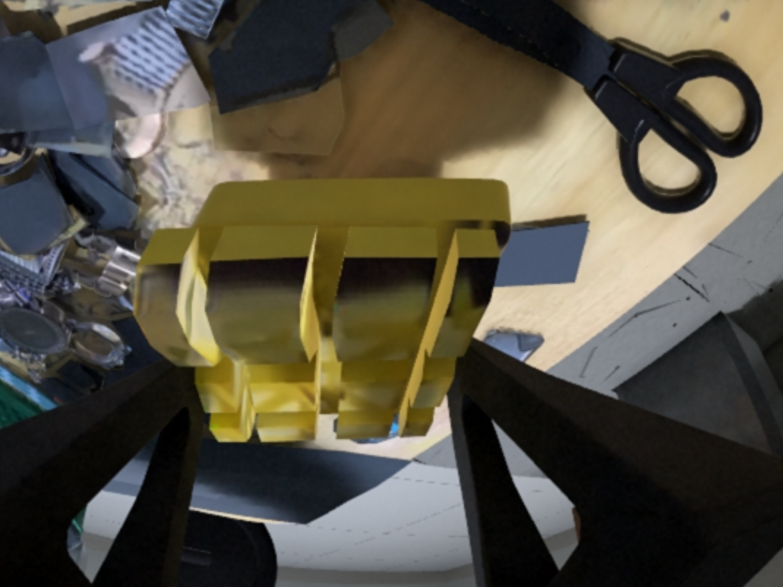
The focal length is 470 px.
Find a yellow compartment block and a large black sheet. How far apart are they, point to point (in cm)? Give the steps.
Yellow compartment block: at (397, 293), depth: about 7.4 cm
Large black sheet: at (229, 464), depth: about 32.5 cm
Gap across the image: about 15.9 cm
Depth gap = 32.5 - 7.4 = 25.1 cm
Distance = sqrt(gap across the image^2 + depth gap^2) = sqrt(15.9^2 + 25.1^2) = 29.7 cm
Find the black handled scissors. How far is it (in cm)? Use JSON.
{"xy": [521, 28], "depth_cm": 10.9}
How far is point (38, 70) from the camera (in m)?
0.109
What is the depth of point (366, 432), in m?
0.115
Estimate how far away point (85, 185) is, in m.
0.146
